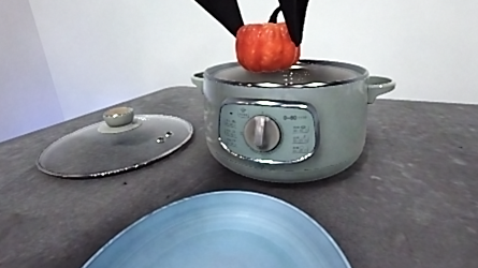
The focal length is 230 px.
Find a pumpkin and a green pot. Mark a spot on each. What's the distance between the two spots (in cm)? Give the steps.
Pumpkin: pixel (273, 45), depth: about 24.1 cm
Green pot: pixel (308, 140), depth: about 24.5 cm
Gap in the image plane: about 10.7 cm
Depth gap = 24.5 - 24.1 = 0.4 cm
Straight-line distance = sqrt(gap in the image plane^2 + depth gap^2) = sqrt(10.7^2 + 0.4^2) = 10.7 cm
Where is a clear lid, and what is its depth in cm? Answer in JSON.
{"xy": [127, 144], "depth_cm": 36.1}
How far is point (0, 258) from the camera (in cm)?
20.7
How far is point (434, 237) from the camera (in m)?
0.220
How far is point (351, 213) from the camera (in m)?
0.250
